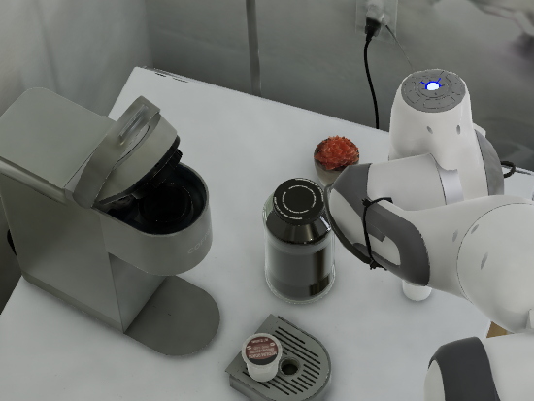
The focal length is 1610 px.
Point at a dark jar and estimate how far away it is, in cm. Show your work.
Location: (301, 247)
Endpoints: (265, 248), (334, 246)
Apparent size = √((334 - 265)² + (248 - 246)²) = 69 px
Actual size ≈ 8.7 cm
Depth = focal length × actual size / apparent size = 1610 × 8.7 / 69 = 203.0 cm
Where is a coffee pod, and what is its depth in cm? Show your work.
Location: (257, 361)
Endpoints: (261, 333), (261, 381)
Apparent size = 381 - 333 = 48 px
Actual size ≈ 6.1 cm
Depth = focal length × actual size / apparent size = 1610 × 6.1 / 48 = 204.6 cm
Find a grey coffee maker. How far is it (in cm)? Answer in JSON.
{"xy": [92, 221], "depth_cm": 186.5}
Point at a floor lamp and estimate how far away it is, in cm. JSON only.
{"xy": [251, 52], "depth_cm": 238.7}
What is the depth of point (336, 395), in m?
2.01
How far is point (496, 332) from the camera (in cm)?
210.3
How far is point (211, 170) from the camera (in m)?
2.21
